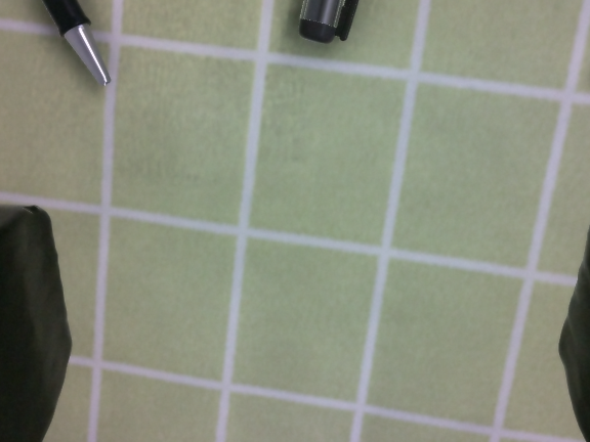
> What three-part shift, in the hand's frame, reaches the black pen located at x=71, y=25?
left 6.0 cm; up 1.0 cm; forward 10.3 cm
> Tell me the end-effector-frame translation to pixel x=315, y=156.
right 0.2 cm; down 2.3 cm; forward 9.6 cm
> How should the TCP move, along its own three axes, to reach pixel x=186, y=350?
left 3.5 cm; down 7.9 cm; forward 8.6 cm
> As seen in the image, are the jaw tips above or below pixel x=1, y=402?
above
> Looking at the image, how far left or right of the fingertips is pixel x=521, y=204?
right 5.6 cm
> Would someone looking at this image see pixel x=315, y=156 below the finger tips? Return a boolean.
false
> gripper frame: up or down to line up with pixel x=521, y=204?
down
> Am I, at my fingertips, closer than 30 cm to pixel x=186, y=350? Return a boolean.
true
